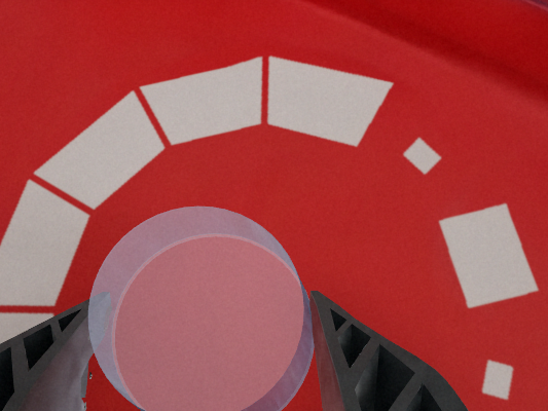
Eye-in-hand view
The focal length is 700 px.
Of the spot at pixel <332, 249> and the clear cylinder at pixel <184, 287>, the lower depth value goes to the clear cylinder at pixel <184, 287>.
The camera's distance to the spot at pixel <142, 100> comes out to 19.1 centimetres.
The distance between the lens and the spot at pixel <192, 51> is 19.5 centimetres.
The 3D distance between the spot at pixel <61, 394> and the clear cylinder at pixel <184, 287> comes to 2.6 centimetres.
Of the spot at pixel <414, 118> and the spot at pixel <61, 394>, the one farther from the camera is the spot at pixel <414, 118>.
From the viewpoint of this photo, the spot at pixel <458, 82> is 18.6 centimetres away.
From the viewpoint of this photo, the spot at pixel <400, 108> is 18.6 centimetres away.
